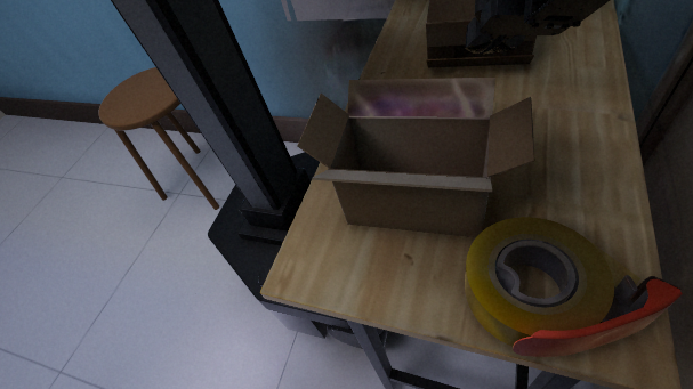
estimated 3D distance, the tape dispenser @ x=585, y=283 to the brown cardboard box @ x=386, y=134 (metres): 0.275
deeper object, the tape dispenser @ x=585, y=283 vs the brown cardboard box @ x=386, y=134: brown cardboard box
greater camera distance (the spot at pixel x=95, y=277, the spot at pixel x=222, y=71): spot at pixel x=95, y=277
